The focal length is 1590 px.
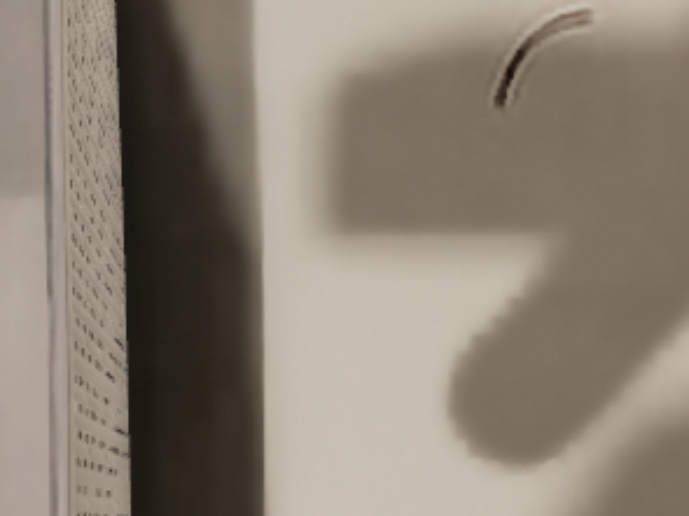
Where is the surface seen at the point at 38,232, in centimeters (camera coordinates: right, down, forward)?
(-8.0, -0.7, 42.1)

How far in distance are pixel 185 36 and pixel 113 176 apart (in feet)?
0.17

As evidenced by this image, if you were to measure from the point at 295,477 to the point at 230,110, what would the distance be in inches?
3.91

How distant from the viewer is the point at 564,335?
0.42 metres

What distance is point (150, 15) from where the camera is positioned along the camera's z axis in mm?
434

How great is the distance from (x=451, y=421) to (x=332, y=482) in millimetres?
35

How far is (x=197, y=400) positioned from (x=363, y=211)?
2.61 inches

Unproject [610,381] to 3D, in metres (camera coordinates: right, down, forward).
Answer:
(0.070, 0.032, 0.414)

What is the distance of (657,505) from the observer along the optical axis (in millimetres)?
409

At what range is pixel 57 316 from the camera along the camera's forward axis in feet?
0.97

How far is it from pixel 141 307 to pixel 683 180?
0.15m

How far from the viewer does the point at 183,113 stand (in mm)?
429

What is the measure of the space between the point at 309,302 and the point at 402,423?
0.04 m

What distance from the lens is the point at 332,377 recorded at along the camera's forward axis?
1.366 ft

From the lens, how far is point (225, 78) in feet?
1.41

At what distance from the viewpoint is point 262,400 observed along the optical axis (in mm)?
416

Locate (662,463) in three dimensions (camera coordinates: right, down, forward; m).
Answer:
(0.083, 0.053, 0.411)

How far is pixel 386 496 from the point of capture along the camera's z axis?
0.41m
